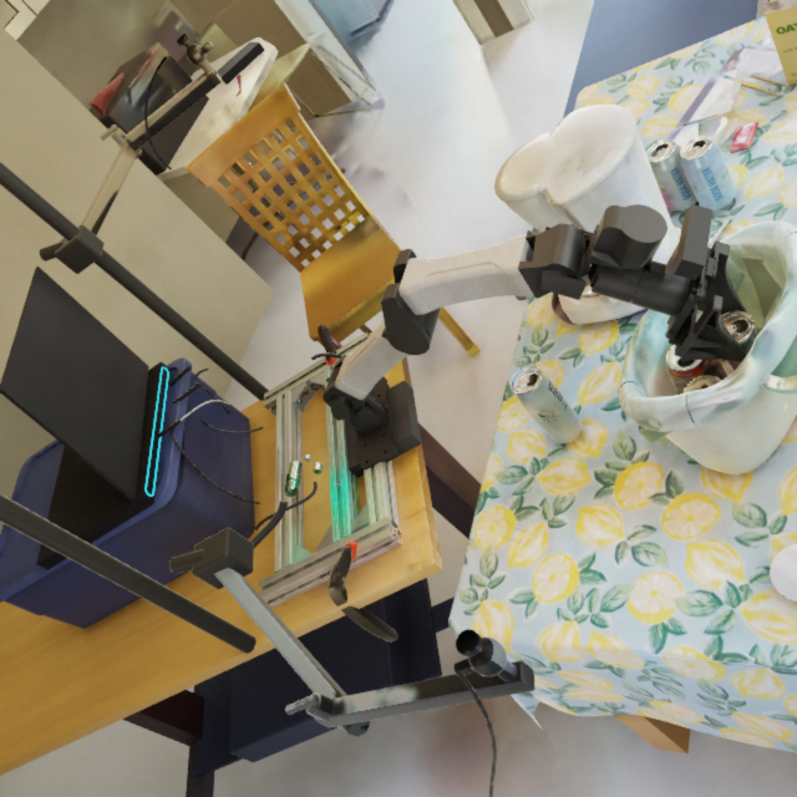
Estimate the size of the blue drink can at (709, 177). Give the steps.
True size ~ 13.0 cm
Edges: (692, 139), (722, 207)
Apparent size = sqrt((722 - 692)**2 + (207 - 139)**2) = 74 px
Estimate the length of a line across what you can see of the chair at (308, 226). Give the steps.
True size ~ 76.0 cm
Edges: (234, 124), (374, 315)
Apparent size = sqrt((374 - 234)**2 + (315 - 124)**2) = 237 px
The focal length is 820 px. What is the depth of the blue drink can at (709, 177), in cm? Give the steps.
Distance = focal length * true size / apparent size = 820 * 13.0 / 74 = 144.1 cm
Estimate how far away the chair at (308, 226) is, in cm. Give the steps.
Distance = focal length * true size / apparent size = 820 * 76.0 / 237 = 263.0 cm
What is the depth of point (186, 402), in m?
1.567
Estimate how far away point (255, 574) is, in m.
1.487
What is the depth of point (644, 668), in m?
1.099
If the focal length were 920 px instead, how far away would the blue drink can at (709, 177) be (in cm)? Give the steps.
Distance = focal length * true size / apparent size = 920 * 13.0 / 74 = 161.6 cm
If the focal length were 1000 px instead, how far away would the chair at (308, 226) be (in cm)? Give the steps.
Distance = focal length * true size / apparent size = 1000 * 76.0 / 237 = 320.7 cm
